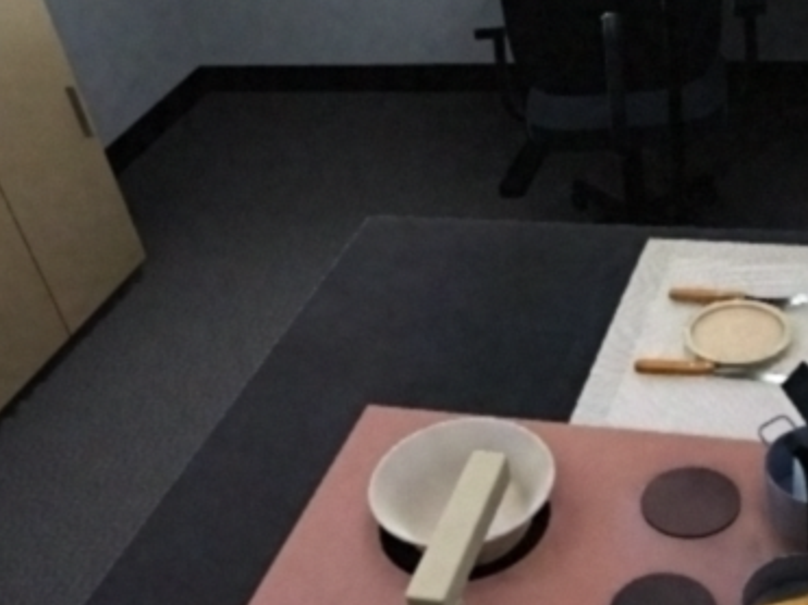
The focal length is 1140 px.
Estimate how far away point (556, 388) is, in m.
1.360
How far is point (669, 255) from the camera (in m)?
1.540
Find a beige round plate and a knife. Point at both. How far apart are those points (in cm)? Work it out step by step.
Beige round plate: at (739, 329), depth: about 138.2 cm
Knife: at (665, 364), depth: about 134.2 cm
Difference in the image plane: about 10.5 cm
Depth difference = 138.2 - 134.2 = 4.0 cm
Distance = sqrt(difference in the image plane^2 + depth difference^2) = sqrt(10.5^2 + 4.0^2) = 11.2 cm
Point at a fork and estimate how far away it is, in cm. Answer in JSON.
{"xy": [715, 299], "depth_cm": 143.6}
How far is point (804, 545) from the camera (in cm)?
105.2
